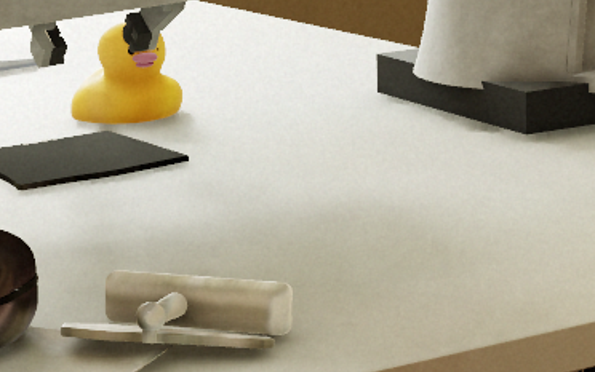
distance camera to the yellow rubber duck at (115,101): 1.42 m.
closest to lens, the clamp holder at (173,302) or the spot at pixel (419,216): The clamp holder at (173,302).
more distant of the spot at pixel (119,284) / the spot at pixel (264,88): The spot at pixel (264,88).
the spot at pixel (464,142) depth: 1.34 m.
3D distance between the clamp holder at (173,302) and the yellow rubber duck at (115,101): 0.48 m.
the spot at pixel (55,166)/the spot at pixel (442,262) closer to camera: The spot at pixel (442,262).
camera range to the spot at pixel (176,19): 1.84 m.
